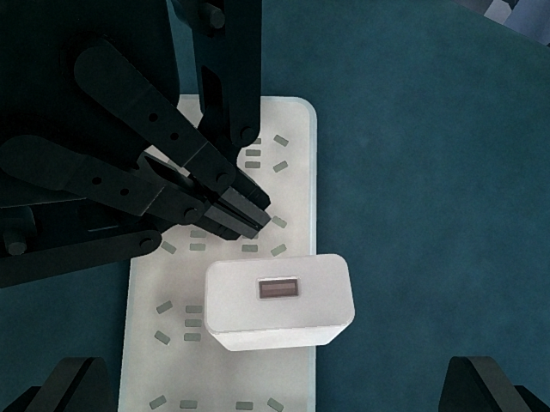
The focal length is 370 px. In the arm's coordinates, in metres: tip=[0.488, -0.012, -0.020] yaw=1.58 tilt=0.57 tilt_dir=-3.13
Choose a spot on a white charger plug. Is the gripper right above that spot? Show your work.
White charger plug: pixel (268, 315)
Where the gripper would land: (276, 337)
Gap right in the image ≈ -0.003 m
Gap up in the image ≈ 0.009 m
Image right, in the arm's axes = (cos(yaw), sin(yaw)) = (cos(1.58), sin(1.58)) = (-0.009, 1.000)
Image up, in the arm's axes = (-sin(yaw), cos(yaw)) = (-1.000, -0.009)
Move = gap right * image right + gap up * image up = -0.003 * (-0.009, 1.000) + 0.009 * (-1.000, -0.009) = (-0.009, -0.003) m
Target = tip + move = (0.488, -0.012) + (-0.009, -0.003) = (0.479, -0.015) m
Length of the move = sqrt((-0.009)^2 + (-0.003)^2) = 0.009 m
Lined up (within 0.02 m)? 0.009 < 0.02, so yes
